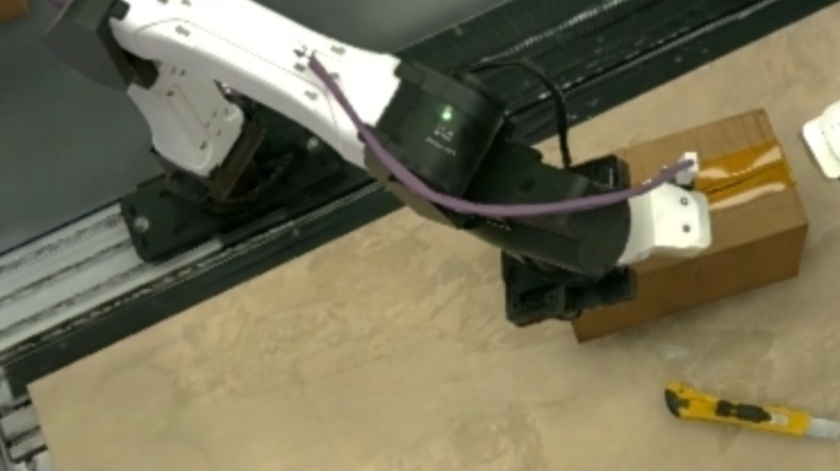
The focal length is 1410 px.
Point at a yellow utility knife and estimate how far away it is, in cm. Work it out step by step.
Position in the image: (725, 412)
Endpoints: (664, 397), (837, 436)
Apparent span = √((837 − 664)² + (436 − 397)²) = 177 px
Physical span ≈ 15.1 cm
Depth = focal length × physical span ÷ apparent span = 1410 × 15.1 ÷ 177 = 120.3 cm
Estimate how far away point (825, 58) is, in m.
1.359
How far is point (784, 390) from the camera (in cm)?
123.4
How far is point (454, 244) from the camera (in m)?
1.306
